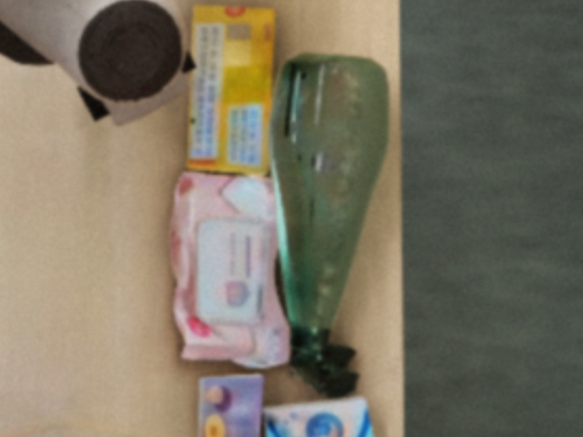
the yellow box seen at x=236, y=121 z distance from camera (feet):
4.0
depth of the green bottle seen at x=315, y=111 (feet):
3.7
viewer distance to the purple box seen at x=219, y=427 (feet):
3.9
the spot at x=184, y=388 camera range (feet):
4.0
range to the pink wet wipes pack seen at x=211, y=246 (feet):
3.9
the spot at x=71, y=192 distance from viewpoint (feet):
4.0
range the purple box seen at x=219, y=427 to the green bottle seen at x=315, y=111 (feet):
0.9
